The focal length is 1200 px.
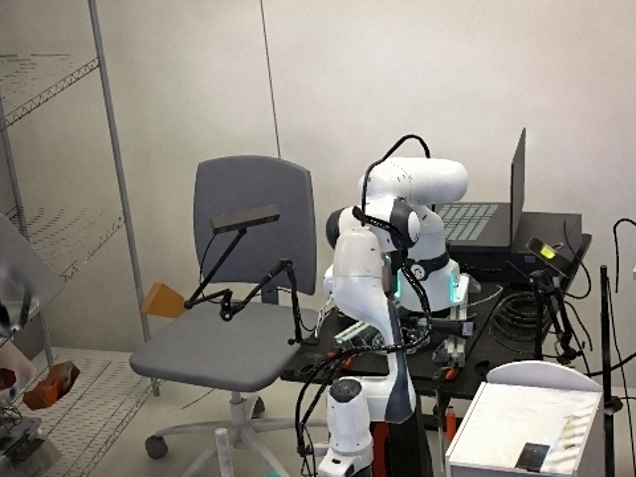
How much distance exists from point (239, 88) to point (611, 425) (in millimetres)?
1882

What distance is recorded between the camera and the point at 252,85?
4078 mm

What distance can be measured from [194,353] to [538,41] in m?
1.429

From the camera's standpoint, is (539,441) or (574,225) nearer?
(539,441)

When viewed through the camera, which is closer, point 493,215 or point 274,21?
point 493,215

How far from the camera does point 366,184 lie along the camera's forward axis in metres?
2.658

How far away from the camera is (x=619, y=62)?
3.645 meters

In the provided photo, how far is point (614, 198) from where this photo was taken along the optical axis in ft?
12.533

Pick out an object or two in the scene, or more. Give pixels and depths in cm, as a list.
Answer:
- laptop [498,232]: 333.2 cm

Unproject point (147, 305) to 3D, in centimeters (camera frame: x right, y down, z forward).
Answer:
(-57.9, 22.8, 409.3)

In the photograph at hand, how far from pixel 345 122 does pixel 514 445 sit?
190.2cm

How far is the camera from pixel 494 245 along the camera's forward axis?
3236 millimetres

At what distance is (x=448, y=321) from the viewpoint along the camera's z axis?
2.918m

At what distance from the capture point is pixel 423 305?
260.0cm

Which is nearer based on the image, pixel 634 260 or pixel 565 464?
pixel 565 464

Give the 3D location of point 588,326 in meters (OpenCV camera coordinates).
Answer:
(0.919, 0.299, 4.027)

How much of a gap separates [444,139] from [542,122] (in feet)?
1.085

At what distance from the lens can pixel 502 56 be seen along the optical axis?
3.756 m
